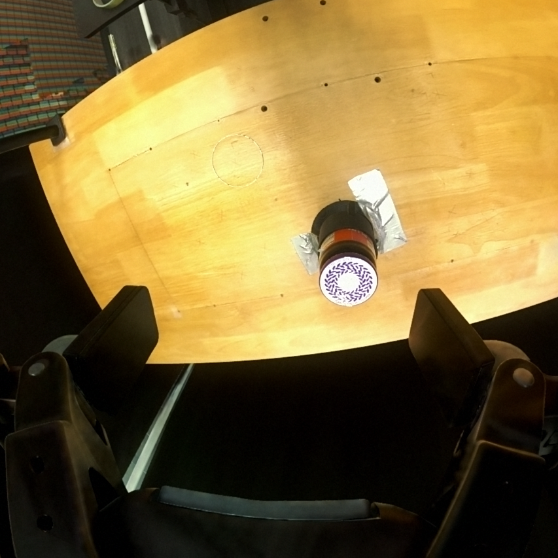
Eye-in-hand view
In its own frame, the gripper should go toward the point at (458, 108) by 9.0 inches right and 4.2 inches up.
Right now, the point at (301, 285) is 15.8 inches from the gripper tips.
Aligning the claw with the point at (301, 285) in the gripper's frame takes 0.6 inches right and 7.4 inches down.
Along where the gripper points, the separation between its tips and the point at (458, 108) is 11.8 inches.
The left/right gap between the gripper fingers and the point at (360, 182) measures 3.8 inches right.
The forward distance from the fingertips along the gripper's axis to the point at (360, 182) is 12.9 inches.
